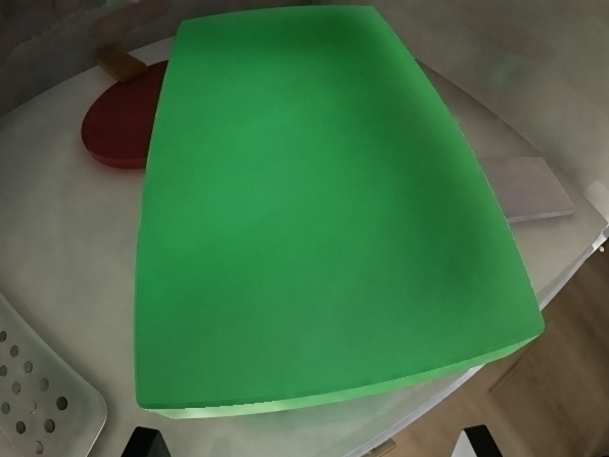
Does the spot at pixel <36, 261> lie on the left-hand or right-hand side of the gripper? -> My answer: left.
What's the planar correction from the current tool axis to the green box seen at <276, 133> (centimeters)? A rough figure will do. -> In the gripper's own frame, pointing the fingers straight at the green box seen at <276, 133> calls for a shift of 1 centimeter to the left and 9 centimeters up.
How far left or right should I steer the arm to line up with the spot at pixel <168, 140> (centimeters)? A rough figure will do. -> For the spot at pixel <168, 140>: 4 centimeters to the left.
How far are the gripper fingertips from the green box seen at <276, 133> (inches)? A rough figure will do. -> 3 inches, roughly.
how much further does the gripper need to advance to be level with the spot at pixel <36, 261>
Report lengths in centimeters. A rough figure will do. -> Around 8 centimeters forward.
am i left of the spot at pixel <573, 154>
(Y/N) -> Y
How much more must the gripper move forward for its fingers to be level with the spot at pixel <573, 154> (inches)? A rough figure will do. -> Roughly 5 inches ahead of the tips.
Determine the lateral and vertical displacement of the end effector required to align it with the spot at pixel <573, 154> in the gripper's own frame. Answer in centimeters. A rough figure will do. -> Aligning the claw with the spot at pixel <573, 154> in the end effector's frame takes 20 centimeters to the right and 9 centimeters up.
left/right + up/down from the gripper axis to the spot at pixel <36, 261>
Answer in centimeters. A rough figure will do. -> The alignment correction needed for the spot at pixel <36, 261> in the gripper's frame is 17 centimeters to the left and 3 centimeters up.
